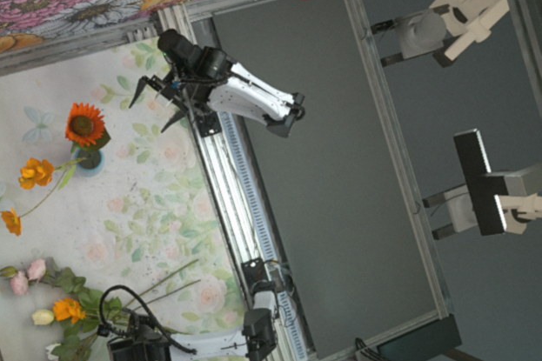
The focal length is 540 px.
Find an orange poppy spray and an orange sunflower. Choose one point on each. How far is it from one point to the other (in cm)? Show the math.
Orange poppy spray: pixel (31, 174), depth: about 116.1 cm
Orange sunflower: pixel (93, 128), depth: about 116.5 cm
Gap in the image plane: about 16.7 cm
Depth gap = 116.5 - 116.1 = 0.4 cm
Straight-line distance = sqrt(gap in the image plane^2 + depth gap^2) = sqrt(16.7^2 + 0.4^2) = 16.7 cm
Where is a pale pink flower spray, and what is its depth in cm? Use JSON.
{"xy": [18, 277], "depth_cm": 147.5}
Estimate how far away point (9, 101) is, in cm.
152.4
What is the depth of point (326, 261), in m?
1.737
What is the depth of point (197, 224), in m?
1.640
